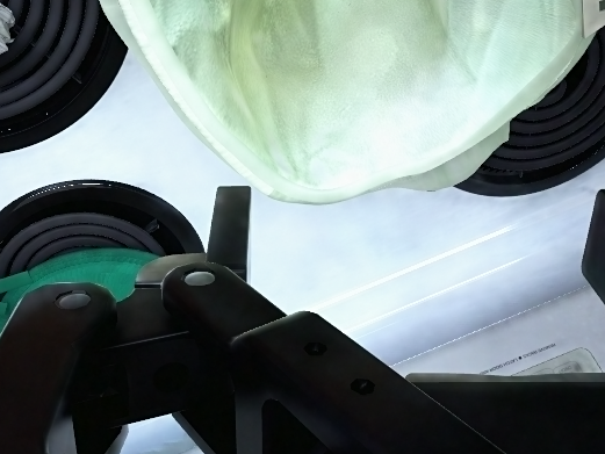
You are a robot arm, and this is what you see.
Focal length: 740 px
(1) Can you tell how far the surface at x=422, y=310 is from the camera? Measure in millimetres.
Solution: Its depth is about 705mm.
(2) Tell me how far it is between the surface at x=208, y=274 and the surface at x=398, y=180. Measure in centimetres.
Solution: Around 28cm, point to point.
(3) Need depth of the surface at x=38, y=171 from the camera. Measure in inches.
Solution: Somewhere near 22in.
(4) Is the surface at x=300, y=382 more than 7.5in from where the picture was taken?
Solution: No.
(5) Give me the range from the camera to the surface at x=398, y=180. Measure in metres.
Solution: Its depth is about 0.38m.
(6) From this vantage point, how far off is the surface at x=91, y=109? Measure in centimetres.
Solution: 55cm from the camera.
